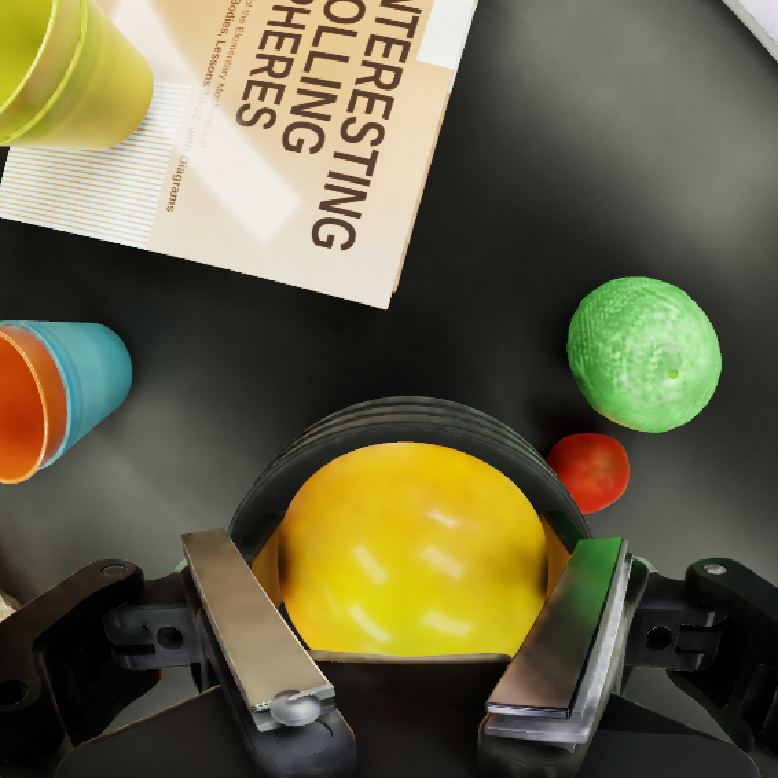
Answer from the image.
What's the sideways correction so the jaws line up with the orange book seen at <344, 48>? Don't use digits.

Left three centimetres

The orange cup seen at <18, 404> or the green ball seen at <648, 327>: which one is nearer the fingertips?

The green ball

In this wrist-cam shot, is the yellow cup seen at <112, 102> right of the fingers? Answer yes or no.

No

Work out how far left or right the blue cup seen at <88, 388> is from the claw. Don't use digits.

Left seventeen centimetres

